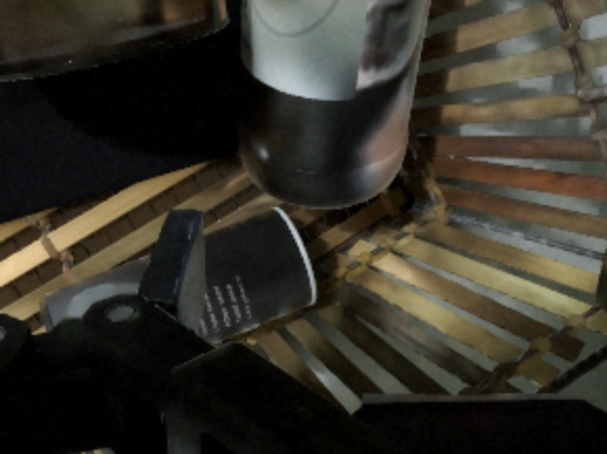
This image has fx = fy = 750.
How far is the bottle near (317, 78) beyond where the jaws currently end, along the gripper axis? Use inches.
2.4 inches
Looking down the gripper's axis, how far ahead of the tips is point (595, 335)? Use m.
0.162 meters
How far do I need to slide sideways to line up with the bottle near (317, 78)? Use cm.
left by 1.6 centimeters
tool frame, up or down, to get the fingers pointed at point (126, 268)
down
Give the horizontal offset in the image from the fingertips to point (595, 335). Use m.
right by 0.135 meters
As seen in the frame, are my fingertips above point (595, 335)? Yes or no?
yes
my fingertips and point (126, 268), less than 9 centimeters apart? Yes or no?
no
